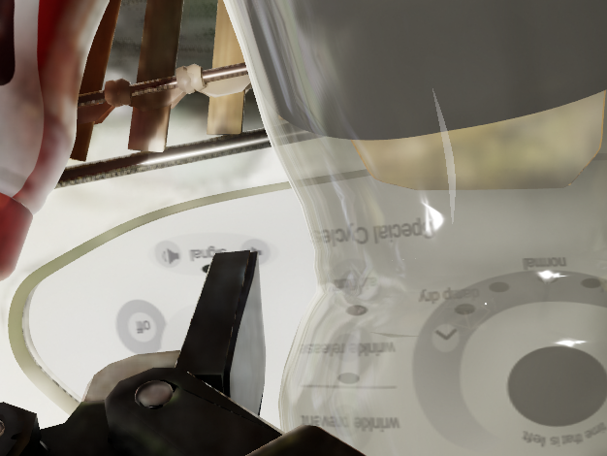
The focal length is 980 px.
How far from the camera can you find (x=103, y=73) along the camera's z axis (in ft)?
0.71

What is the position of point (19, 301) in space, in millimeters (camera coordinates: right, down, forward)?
(-92, 23, 322)

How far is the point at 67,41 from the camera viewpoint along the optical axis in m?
0.18

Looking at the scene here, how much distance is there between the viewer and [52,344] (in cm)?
32.1

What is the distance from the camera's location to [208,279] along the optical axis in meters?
0.14

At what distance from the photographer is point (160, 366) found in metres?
0.13

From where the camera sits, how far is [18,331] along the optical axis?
1.051 ft

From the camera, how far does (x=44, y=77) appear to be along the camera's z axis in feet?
0.56

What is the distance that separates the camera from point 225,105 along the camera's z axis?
0.697 ft

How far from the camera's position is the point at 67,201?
0.33 m
